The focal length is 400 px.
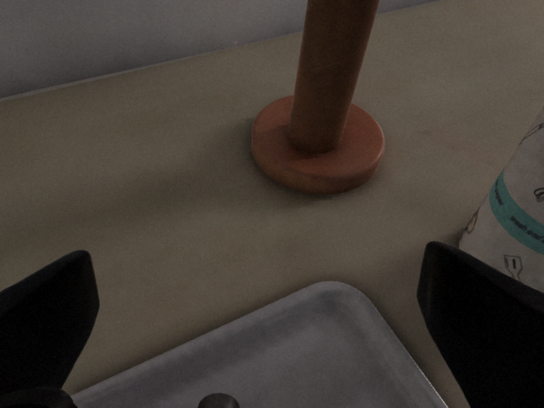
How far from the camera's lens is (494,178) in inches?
15.21

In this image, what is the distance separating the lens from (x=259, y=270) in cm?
30.6

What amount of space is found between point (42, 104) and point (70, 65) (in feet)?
0.173

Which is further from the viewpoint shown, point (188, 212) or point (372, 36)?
point (372, 36)

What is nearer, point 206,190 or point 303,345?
point 303,345

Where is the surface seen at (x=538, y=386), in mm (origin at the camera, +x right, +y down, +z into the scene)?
(51, 35, 77)

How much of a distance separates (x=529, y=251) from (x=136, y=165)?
0.321 meters

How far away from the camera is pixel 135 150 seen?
15.12 inches

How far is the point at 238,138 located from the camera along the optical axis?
0.403 m

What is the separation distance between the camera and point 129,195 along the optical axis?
34.7 centimetres

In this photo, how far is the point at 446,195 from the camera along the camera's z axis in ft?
1.208

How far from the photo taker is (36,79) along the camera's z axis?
0.427 metres

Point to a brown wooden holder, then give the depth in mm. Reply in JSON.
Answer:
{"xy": [354, 167], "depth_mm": 354}

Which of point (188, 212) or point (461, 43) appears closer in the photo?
point (188, 212)

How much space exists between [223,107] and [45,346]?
0.367 m

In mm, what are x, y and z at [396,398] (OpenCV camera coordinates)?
(77, 121, 249)

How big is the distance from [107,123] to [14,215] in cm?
12.9

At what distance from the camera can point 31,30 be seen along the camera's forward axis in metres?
0.394
